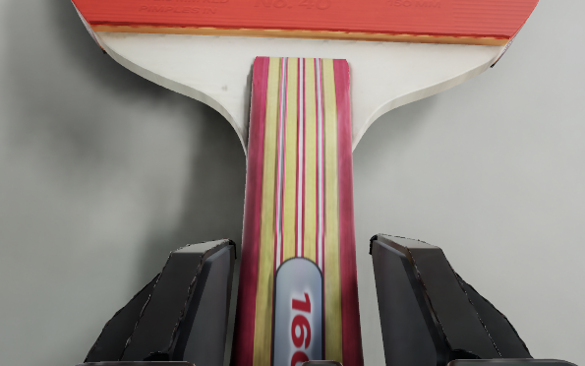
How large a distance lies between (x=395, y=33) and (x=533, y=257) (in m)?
0.08

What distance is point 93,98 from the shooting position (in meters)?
0.15

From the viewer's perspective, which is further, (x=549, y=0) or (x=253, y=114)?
(x=549, y=0)

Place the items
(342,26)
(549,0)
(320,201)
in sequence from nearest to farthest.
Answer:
1. (320,201)
2. (342,26)
3. (549,0)

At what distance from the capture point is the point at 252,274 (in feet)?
0.31

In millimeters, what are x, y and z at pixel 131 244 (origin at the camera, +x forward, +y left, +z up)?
(138, 46, -17)

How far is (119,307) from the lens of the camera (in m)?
0.13

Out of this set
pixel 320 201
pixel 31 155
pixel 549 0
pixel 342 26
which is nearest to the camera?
pixel 320 201

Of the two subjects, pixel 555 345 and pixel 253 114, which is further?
pixel 555 345

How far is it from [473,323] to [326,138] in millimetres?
54

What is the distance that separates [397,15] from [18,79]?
0.393ft

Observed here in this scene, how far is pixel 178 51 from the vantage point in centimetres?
12.5

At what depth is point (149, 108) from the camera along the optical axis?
153mm

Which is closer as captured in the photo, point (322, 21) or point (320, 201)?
point (320, 201)

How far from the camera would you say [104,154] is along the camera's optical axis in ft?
0.48

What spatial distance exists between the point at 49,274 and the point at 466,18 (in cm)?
13.2

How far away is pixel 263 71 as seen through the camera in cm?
11.9

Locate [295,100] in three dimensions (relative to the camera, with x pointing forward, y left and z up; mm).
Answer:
(111, -1, 19)

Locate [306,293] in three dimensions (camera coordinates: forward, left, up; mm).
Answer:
(92, -3, -21)

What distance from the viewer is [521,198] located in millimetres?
148

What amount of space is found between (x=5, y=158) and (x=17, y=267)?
0.03m

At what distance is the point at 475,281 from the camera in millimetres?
138
